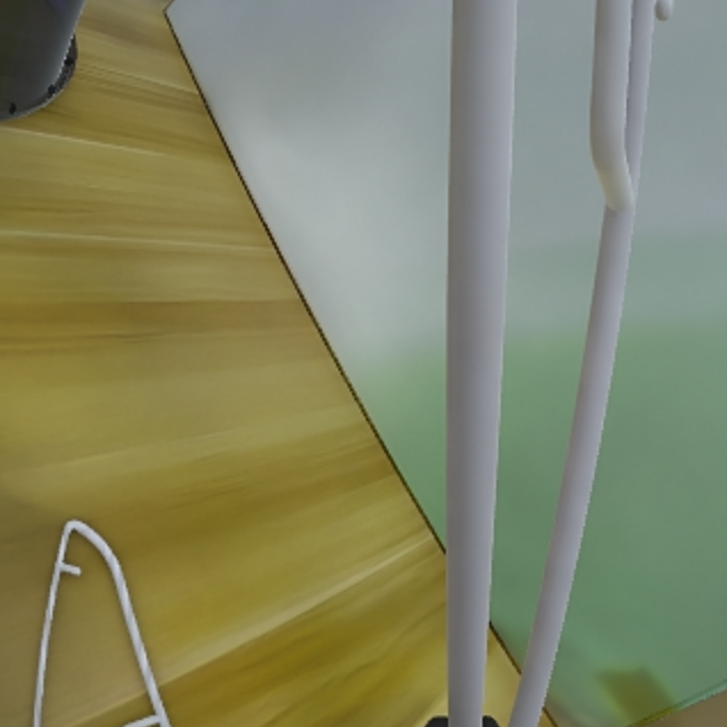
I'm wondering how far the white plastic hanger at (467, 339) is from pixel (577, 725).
Roughly 29 inches.

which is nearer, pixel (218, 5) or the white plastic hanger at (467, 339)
The white plastic hanger at (467, 339).

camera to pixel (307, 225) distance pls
Roughly 30 inches.

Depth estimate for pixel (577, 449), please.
Roughly 5 inches.

